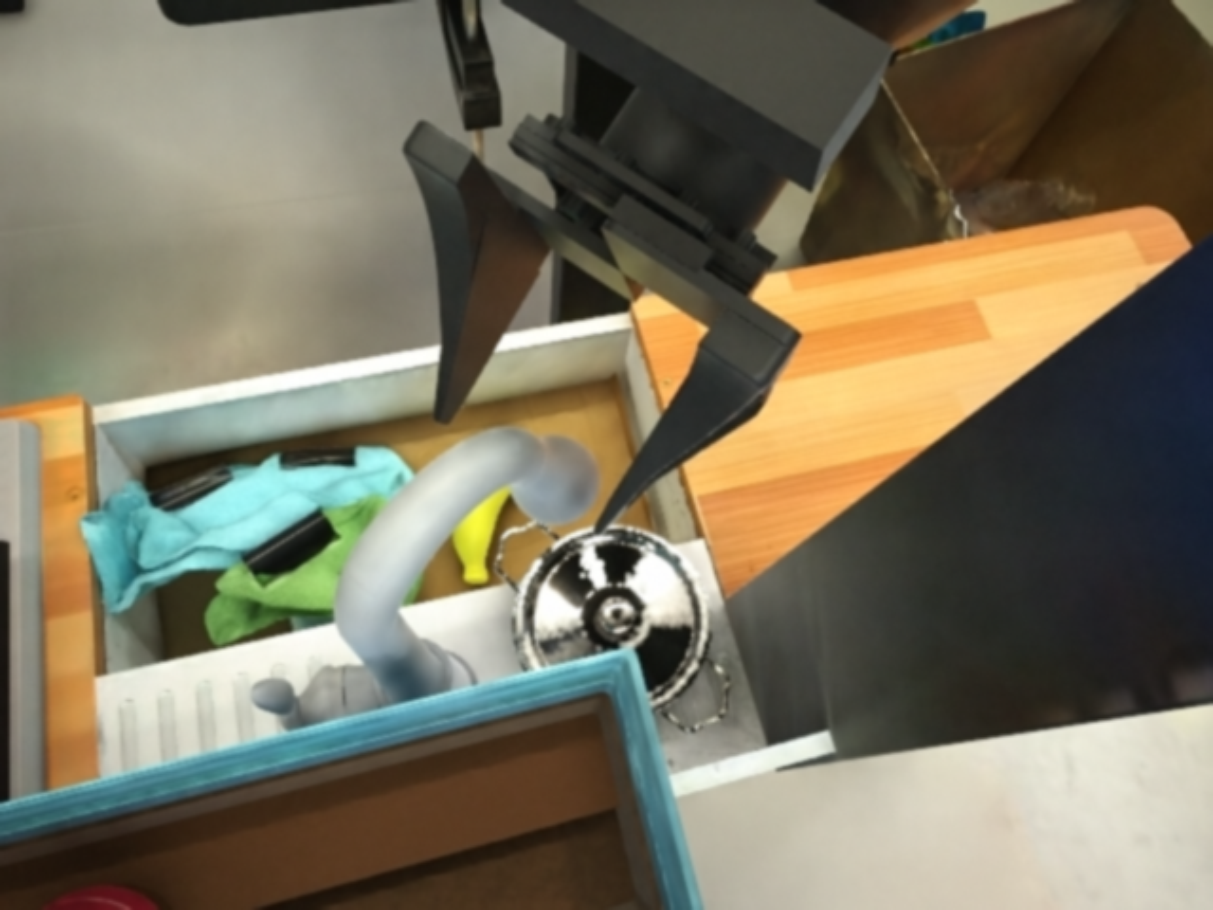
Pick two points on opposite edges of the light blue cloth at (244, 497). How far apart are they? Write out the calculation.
Physical size ~ 17.1 cm
Edge pixels: (90, 560), (367, 447)
Apparent size = sqrt((367 - 90)**2 + (560 - 447)**2) = 299 px
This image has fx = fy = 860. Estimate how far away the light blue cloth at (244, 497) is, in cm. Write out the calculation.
Depth = focal length * physical size / apparent size = 860 * 17.1 / 299 = 49.2 cm
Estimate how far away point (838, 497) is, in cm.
50.3
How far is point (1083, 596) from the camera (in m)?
0.187
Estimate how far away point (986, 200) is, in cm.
129.3
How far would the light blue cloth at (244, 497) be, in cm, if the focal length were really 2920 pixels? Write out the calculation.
Depth = focal length * physical size / apparent size = 2920 * 17.1 / 299 = 167.0 cm
